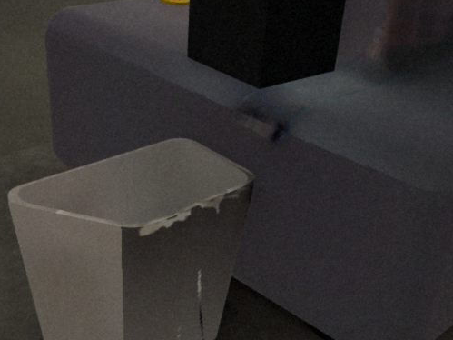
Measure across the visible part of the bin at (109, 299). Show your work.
Actual size ≈ 25.8 cm
Edge pixels: (31, 294), (240, 239)
Size in pixels = √((240 − 31)² + (294 − 239)²) = 216 px
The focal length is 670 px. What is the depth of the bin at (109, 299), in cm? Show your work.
Depth = focal length × actual size ÷ size in pixels = 670 × 25.8 ÷ 216 = 80.0 cm
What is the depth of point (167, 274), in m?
0.764
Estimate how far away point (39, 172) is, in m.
1.301
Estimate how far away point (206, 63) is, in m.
0.869
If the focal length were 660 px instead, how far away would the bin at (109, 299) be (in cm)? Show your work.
Depth = focal length × actual size ÷ size in pixels = 660 × 25.8 ÷ 216 = 78.8 cm
